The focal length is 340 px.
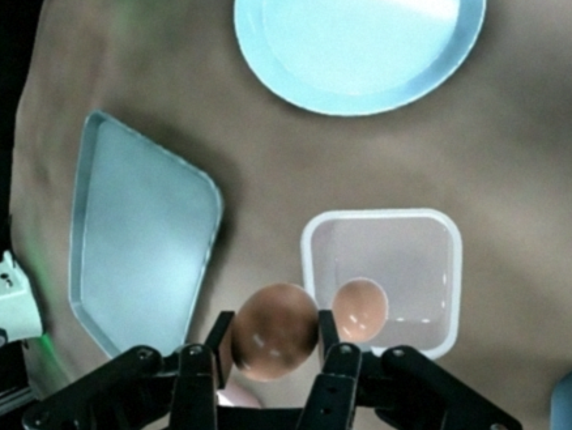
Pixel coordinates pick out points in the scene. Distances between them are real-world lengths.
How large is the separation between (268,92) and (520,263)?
23.2cm

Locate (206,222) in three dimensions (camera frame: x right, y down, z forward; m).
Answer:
(-0.074, 0.007, 0.313)

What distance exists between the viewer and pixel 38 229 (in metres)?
0.539

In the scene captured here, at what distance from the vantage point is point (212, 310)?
0.335 meters

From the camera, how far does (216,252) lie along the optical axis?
1.043 feet

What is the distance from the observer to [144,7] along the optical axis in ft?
1.039

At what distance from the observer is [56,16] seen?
42.1cm

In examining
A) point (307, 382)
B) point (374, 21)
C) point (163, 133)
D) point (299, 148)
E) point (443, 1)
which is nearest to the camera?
point (443, 1)

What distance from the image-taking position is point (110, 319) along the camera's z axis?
1.447ft

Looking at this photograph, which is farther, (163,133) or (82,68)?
(82,68)

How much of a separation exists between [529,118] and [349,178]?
0.138m

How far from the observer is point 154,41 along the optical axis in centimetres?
31.5

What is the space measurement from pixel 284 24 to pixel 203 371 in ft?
0.797

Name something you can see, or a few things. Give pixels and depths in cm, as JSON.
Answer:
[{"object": "tray", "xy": [115, 275], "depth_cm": 40.9}, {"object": "egg", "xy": [276, 340], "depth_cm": 13.4}]

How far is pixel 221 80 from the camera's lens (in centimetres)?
28.3

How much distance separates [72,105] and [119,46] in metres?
0.137

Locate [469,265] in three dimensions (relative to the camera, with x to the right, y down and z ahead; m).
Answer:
(0.129, 0.036, 0.213)

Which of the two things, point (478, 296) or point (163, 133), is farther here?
point (163, 133)
